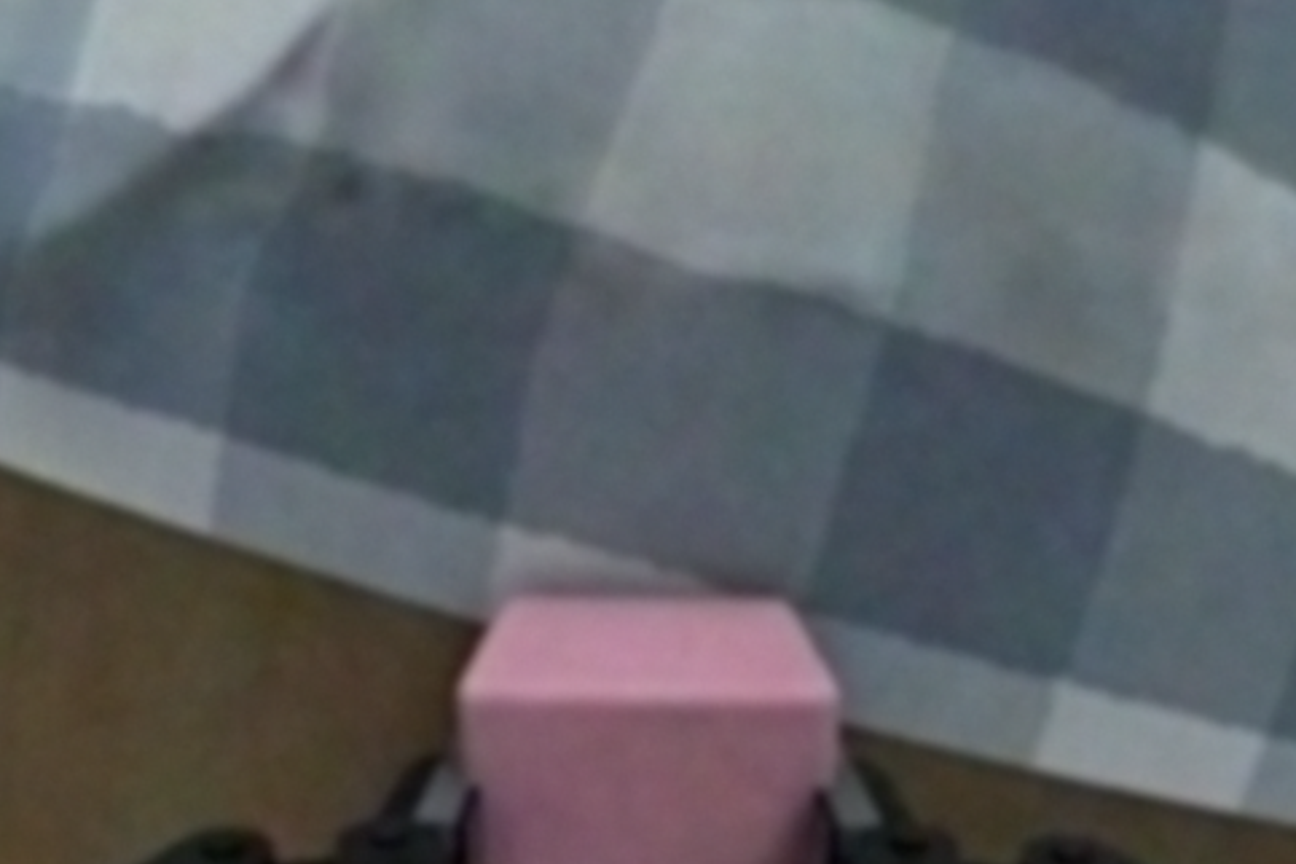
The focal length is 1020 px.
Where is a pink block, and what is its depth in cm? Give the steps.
Location: (631, 833)
Edges: (482, 799), (813, 799)
Apparent size = 813 - 482 = 331 px
Real size: about 4.3 cm
Distance from the camera = focal length * real size / apparent size = 1020 * 4.3 / 331 = 13.3 cm
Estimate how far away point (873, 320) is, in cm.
16.9
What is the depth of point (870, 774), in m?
0.140
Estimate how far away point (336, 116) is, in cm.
16.4
